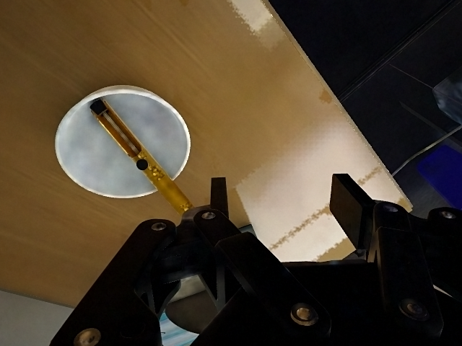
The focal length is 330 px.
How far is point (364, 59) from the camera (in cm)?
135.6
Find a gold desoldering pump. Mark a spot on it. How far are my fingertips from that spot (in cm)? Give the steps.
Where the fingertips would meet: at (277, 189), depth ≈ 17.4 cm
Gold desoldering pump: at (128, 143), depth ≈ 34.3 cm
Ahead = object depth − fingertip depth = 34.3 − 17.4 = 16.9 cm
Right of the fingertips ≈ -13.1 cm
Down from the fingertips ≈ -3.9 cm
Straight-line distance = √(ahead² + right² + down²) = √(16.9² + (-13.1)² + (-3.9)²) = 21.7 cm
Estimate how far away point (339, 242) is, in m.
0.661
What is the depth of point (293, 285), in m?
0.082
